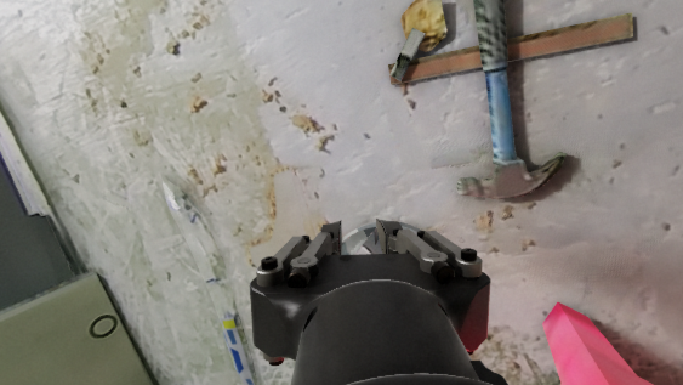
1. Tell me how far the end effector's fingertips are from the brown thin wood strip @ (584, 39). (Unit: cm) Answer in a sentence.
It's 29.0 cm.
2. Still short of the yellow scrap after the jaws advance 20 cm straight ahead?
No.
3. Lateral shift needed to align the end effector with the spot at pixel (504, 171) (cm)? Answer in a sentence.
It comes to 15.8 cm right.
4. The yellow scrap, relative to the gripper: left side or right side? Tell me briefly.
Hmm, right.
